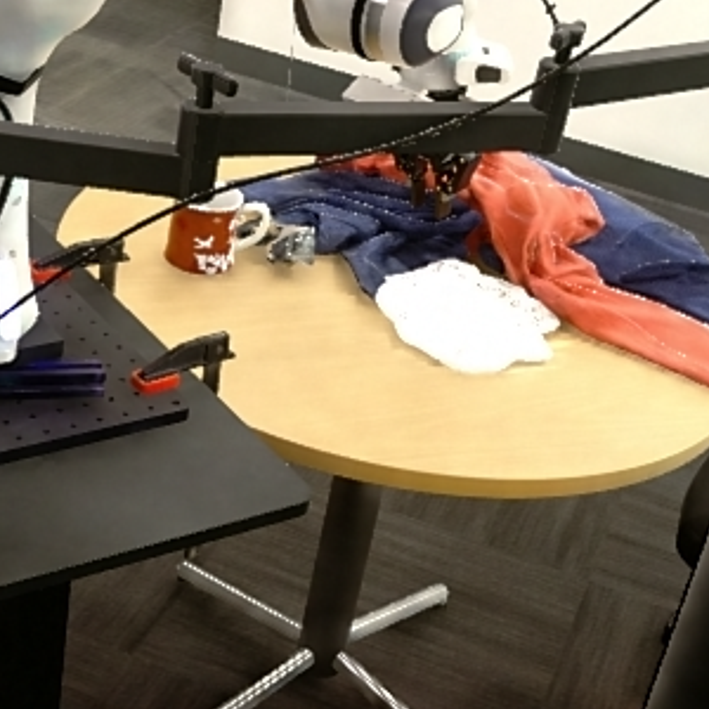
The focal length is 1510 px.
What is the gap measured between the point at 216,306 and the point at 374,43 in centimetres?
37.5

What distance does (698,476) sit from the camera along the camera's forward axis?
2.160 m

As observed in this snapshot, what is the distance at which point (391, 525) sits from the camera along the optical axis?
9.004ft

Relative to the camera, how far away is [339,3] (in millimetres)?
1686

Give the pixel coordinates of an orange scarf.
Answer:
[544, 218]

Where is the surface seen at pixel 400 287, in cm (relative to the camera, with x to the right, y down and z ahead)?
(5.9, -8.5, 193.4)

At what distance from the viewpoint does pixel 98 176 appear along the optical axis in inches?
32.47

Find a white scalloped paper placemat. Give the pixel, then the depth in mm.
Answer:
(447,287), 1936 mm

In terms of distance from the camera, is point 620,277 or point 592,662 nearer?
point 620,277

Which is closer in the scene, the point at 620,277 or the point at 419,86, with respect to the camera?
the point at 419,86

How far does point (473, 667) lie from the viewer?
2440mm

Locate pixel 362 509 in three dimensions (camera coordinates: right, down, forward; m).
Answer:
(0.012, 0.221, 2.141)

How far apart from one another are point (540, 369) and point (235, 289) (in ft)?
1.280

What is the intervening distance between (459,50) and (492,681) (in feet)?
3.608

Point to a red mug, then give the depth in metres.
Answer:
(213, 230), 1.875 metres

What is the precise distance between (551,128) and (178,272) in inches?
40.88

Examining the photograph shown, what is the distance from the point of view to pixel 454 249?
2.051 m

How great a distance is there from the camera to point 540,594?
8.676 feet

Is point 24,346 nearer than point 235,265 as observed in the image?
Yes

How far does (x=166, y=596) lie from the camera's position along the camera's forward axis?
2456 mm
